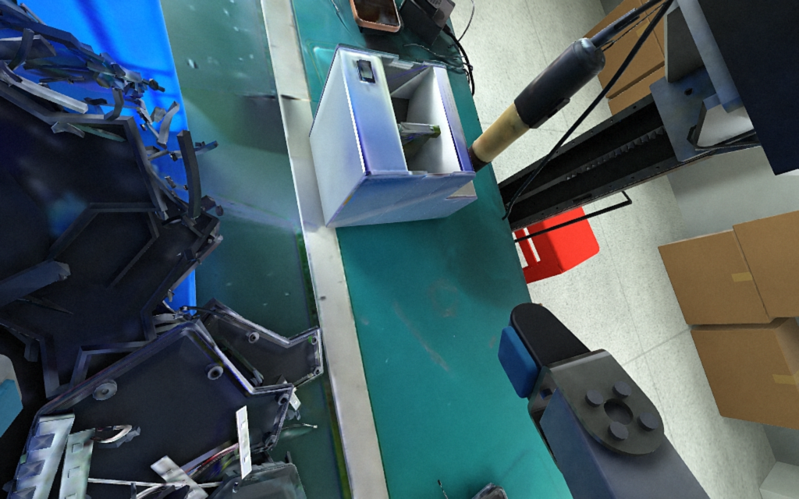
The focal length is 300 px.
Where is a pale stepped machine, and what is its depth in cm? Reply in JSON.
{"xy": [374, 118], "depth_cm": 26.8}
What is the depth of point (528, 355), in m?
0.098
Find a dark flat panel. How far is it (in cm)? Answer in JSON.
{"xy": [136, 398], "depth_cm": 18.5}
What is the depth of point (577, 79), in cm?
29.1
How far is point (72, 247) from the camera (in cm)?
18.4
